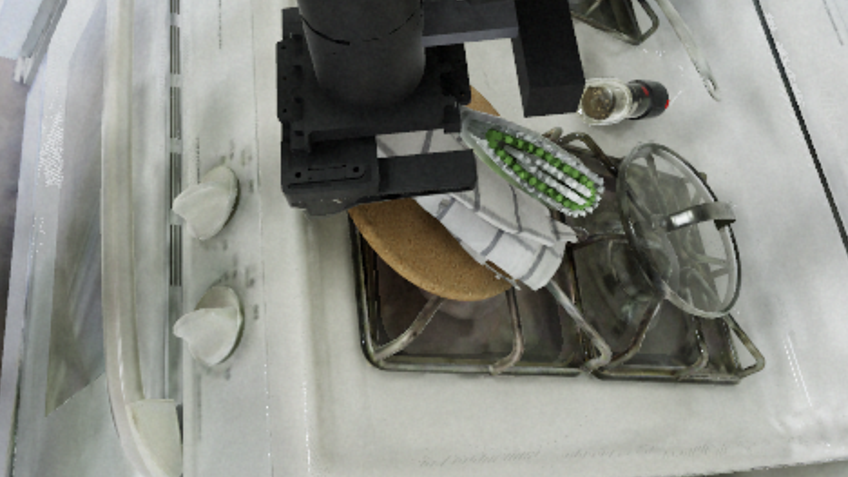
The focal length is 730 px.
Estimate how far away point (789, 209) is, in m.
0.759
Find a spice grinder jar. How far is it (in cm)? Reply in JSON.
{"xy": [629, 102], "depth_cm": 70.5}
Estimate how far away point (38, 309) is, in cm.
93.7
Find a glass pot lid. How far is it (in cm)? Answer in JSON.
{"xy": [660, 205], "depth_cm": 63.6}
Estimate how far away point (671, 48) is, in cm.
88.3
